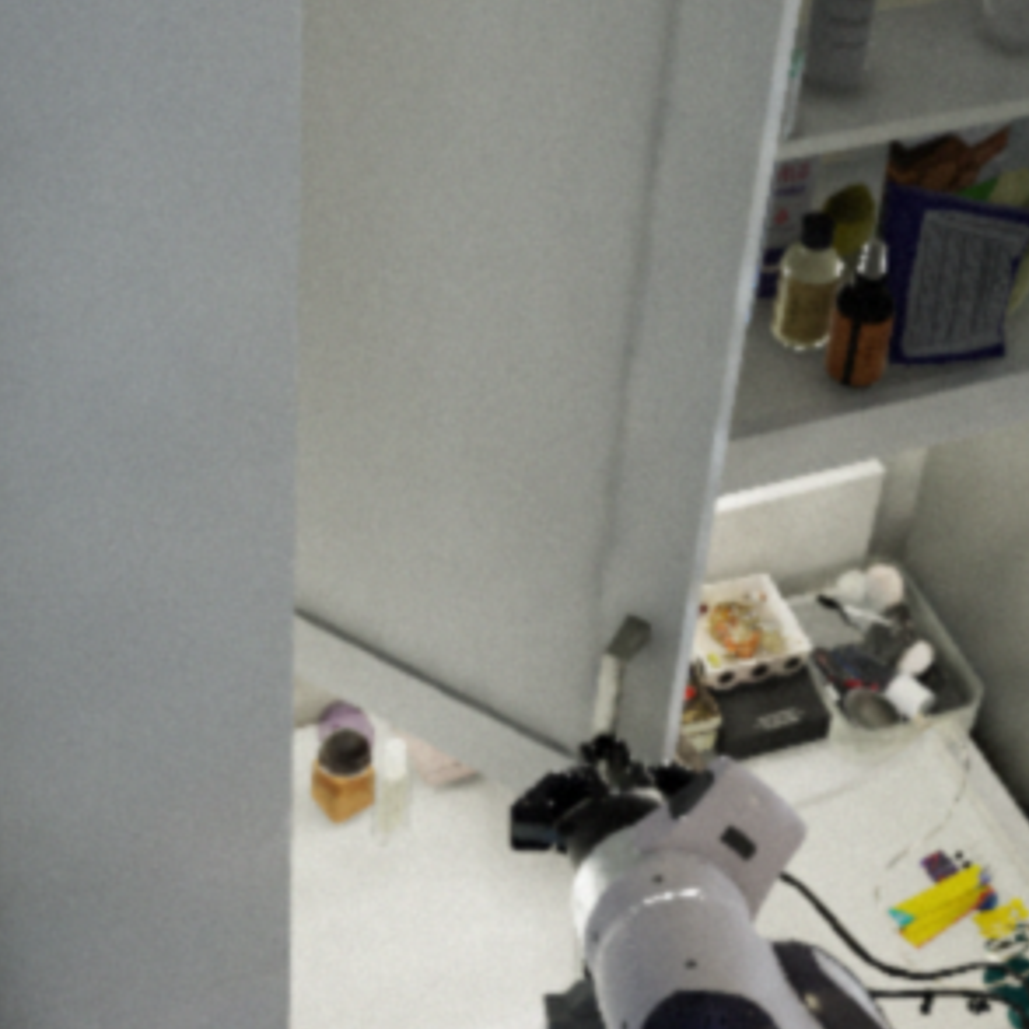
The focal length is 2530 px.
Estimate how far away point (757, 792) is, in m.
1.33
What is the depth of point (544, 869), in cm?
224.2
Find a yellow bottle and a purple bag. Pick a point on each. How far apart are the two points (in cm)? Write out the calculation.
Yellow bottle: at (817, 285), depth ≈ 193.9 cm
Purple bag: at (957, 313), depth ≈ 197.0 cm
Offset in the image plane ≈ 11.1 cm
Depth offset = 197.0 - 193.9 = 3.1 cm
Total distance = √(offset in the image plane² + depth offset²) = √(11.1² + 3.1²) = 11.5 cm
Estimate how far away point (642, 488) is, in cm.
141.3
